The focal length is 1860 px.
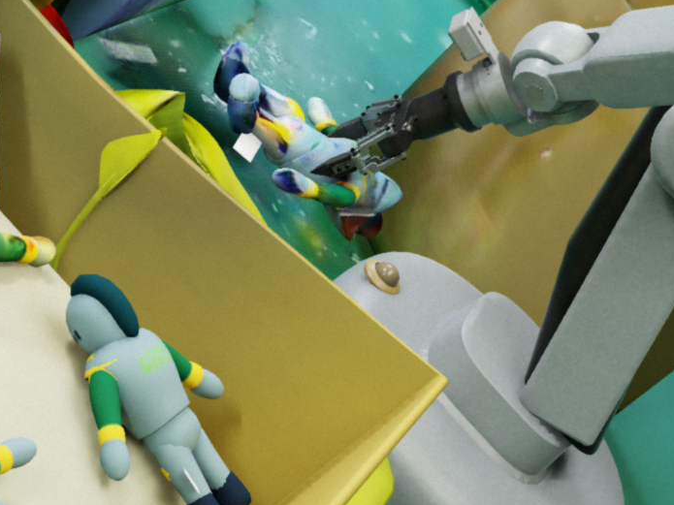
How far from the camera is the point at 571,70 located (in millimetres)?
1935

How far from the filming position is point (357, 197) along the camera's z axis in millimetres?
2079

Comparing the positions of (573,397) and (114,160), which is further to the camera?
(573,397)

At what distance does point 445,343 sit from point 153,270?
2.652 feet

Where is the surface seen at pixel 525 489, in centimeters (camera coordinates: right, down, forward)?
(25.2, 31.7, 250.8)

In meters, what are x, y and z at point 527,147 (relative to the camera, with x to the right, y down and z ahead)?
(0.303, -0.167, 2.977)

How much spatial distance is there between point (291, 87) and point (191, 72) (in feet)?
0.937

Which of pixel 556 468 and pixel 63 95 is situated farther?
pixel 556 468

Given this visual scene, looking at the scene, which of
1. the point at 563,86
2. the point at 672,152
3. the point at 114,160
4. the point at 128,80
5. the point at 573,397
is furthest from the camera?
the point at 128,80

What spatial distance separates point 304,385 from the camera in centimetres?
176.3

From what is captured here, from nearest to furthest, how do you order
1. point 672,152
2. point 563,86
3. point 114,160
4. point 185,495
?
point 185,495
point 114,160
point 563,86
point 672,152

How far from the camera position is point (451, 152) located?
3086mm

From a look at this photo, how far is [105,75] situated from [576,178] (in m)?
0.768

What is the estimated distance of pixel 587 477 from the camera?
2.662 metres

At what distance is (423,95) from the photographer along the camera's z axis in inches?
80.66

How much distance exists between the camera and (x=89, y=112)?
69.60 inches

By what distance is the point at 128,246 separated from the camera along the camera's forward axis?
1.789 m

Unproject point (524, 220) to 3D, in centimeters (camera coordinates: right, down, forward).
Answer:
(29.8, -5.1, 297.4)

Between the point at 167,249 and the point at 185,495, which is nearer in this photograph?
the point at 185,495

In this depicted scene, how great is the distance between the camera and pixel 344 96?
3560 millimetres

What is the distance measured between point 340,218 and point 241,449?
1.247 ft

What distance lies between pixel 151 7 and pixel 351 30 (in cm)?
76.1

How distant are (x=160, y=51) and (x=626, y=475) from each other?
1138mm
